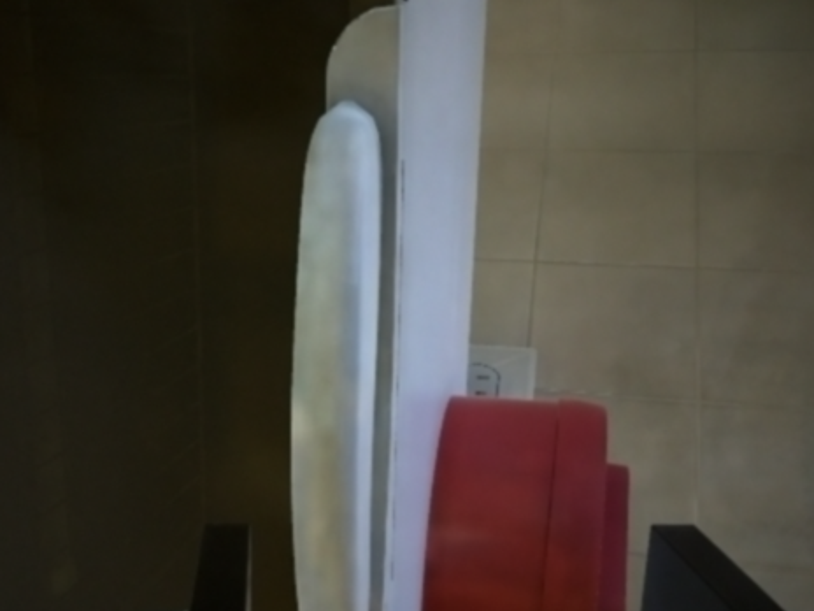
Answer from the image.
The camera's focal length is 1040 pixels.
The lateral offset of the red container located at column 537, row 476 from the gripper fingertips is 2.6 inches to the right.
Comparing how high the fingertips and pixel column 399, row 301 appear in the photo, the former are lower.
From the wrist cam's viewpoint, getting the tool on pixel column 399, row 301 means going up.
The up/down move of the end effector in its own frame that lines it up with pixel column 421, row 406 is 0.7 inches down.
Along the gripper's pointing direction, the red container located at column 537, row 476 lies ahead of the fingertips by 7.5 inches.
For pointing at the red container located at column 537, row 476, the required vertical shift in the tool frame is down.
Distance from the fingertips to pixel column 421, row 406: 6.4 inches.
